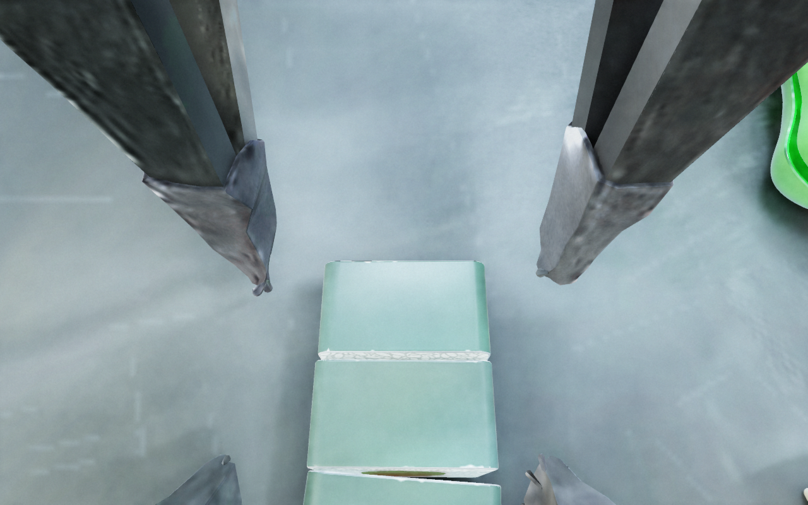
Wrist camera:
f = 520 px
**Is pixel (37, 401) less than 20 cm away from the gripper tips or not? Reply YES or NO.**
YES

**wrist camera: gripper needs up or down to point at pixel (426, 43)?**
Head up to aim at pixel (426, 43).

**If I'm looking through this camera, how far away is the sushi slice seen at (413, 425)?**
About 10.1 cm.

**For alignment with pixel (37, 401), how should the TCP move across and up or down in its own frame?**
The gripper should go 9.6 cm to the left and 2.4 cm down.

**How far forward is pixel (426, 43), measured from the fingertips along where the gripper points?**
That'd be 15.0 cm.

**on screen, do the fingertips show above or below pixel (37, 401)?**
The fingertips appear below pixel (37, 401) in the picture.

